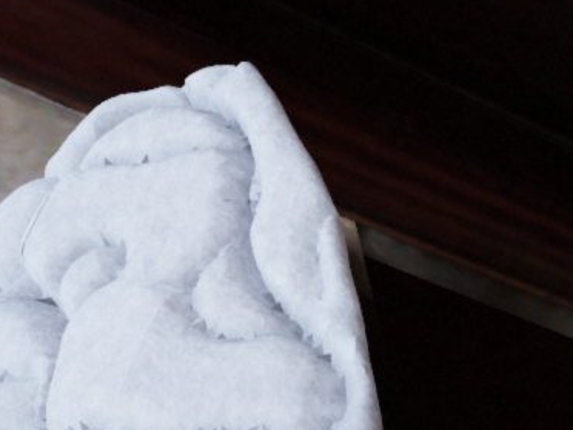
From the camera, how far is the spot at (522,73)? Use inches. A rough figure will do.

Roughly 32 inches from the viewpoint.

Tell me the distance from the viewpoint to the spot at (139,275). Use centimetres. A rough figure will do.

Somewhere near 40 centimetres.

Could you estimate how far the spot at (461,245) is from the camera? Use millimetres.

744 millimetres or so.

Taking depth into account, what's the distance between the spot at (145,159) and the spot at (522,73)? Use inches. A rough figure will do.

Around 17 inches, point to point.

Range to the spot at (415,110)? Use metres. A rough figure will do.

Depth: 0.72 metres.

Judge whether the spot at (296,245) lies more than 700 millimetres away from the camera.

No

